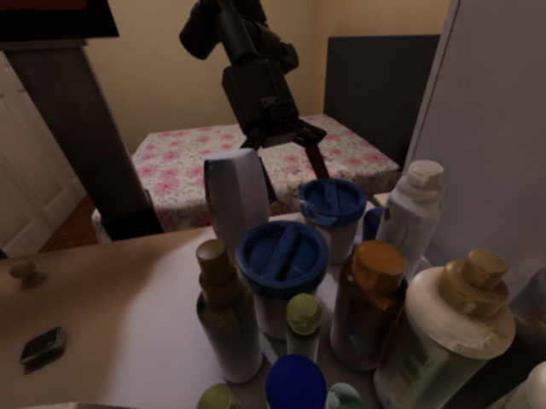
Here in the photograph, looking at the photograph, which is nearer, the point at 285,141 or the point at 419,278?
the point at 419,278

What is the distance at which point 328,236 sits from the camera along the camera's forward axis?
0.299 metres

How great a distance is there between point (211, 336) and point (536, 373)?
174 millimetres

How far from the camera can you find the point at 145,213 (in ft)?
2.630

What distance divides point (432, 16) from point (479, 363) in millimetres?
1635

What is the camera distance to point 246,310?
0.169 metres

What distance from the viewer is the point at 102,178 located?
0.695 metres

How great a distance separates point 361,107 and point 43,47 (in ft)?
5.991

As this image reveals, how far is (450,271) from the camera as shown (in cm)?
12.6

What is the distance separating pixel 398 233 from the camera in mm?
213

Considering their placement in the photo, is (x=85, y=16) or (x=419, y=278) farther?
(x=85, y=16)

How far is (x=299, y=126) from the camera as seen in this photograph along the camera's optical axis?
0.373m

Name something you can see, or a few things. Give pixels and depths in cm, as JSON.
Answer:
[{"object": "cream bottle", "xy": [437, 346], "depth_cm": 12.9}]

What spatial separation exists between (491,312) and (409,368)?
0.069 metres

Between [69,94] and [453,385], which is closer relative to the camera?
[453,385]

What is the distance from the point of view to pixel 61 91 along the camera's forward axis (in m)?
0.565

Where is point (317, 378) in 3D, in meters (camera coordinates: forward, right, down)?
(0.117, 0.022, 0.085)

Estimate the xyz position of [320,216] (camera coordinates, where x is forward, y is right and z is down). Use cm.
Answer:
(27.8, 5.5, 1.3)
